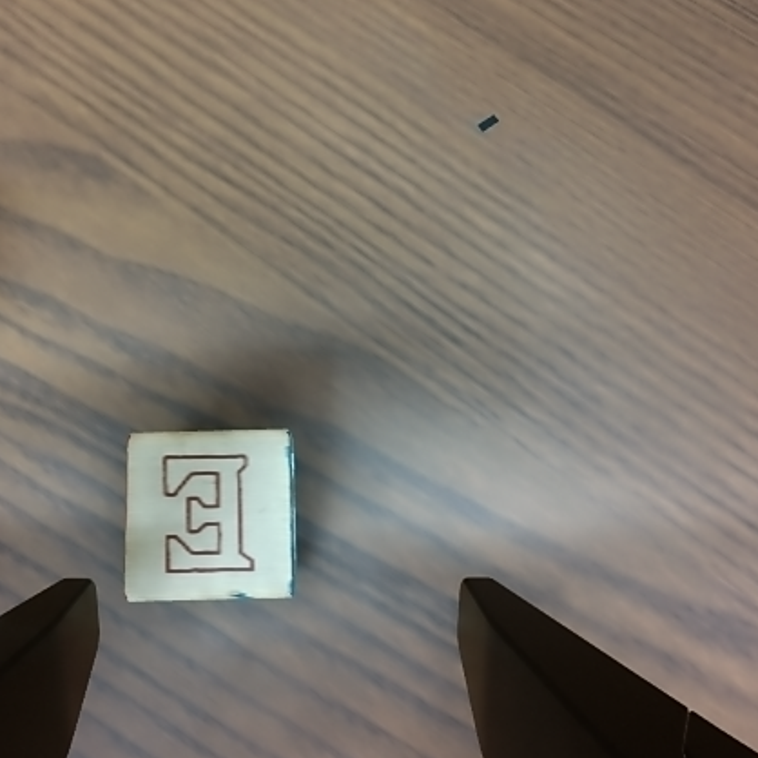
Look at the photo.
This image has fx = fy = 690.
Input: Looking at the block at (243,488), how wide is it (centimetres)?
Output: 3.0
